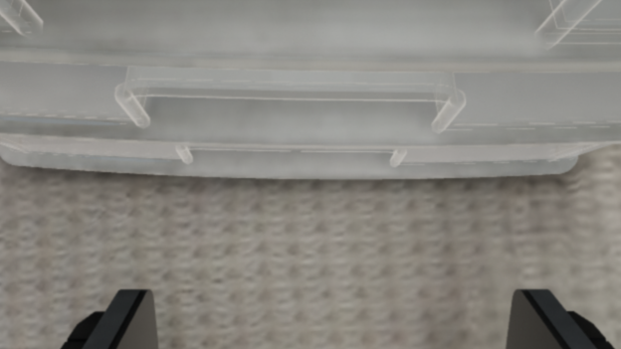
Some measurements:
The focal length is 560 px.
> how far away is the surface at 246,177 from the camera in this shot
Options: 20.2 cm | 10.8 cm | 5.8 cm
20.2 cm
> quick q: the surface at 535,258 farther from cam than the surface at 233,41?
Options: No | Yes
Yes
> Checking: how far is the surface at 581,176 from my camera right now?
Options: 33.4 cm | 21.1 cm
21.1 cm
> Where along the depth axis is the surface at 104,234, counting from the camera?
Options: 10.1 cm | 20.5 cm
20.5 cm
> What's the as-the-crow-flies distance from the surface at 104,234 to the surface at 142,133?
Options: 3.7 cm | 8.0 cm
8.0 cm
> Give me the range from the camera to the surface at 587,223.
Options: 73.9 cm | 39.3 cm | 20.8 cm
20.8 cm
